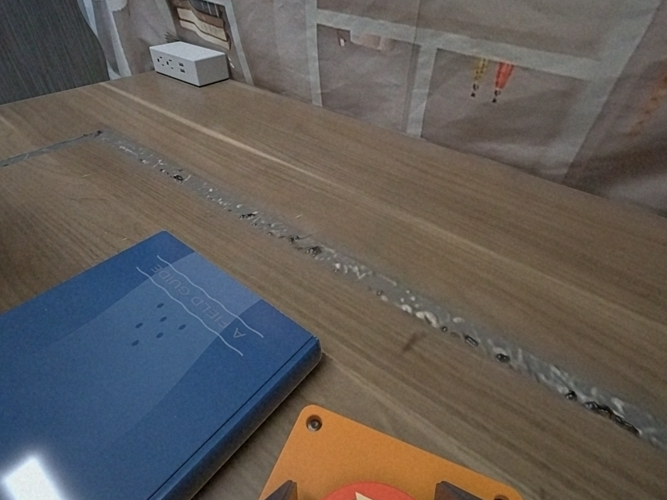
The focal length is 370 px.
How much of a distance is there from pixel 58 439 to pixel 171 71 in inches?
26.12

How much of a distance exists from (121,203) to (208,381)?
25.3cm

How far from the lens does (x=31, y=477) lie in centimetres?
16.5

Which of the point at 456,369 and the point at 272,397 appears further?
the point at 456,369

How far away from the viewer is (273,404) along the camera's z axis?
0.206 meters

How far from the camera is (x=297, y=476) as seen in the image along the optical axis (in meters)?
0.113

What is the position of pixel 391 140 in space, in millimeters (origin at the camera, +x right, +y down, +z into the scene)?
(77, -147, 494)

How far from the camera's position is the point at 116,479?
16.6cm

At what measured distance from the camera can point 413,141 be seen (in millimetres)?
494

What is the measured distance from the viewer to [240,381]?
0.662ft

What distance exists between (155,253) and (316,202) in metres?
0.163

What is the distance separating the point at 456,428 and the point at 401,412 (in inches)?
1.22

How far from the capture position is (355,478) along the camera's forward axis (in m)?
0.113

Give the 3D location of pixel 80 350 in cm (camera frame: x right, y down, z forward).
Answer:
(-14.4, 5.7, 21.3)

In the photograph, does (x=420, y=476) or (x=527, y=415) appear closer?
(x=420, y=476)

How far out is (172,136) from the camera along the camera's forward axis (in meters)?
0.491

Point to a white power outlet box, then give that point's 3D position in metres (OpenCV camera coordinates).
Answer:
[187, 56], at (-0.251, -0.332, 0.628)

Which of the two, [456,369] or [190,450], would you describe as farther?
[456,369]
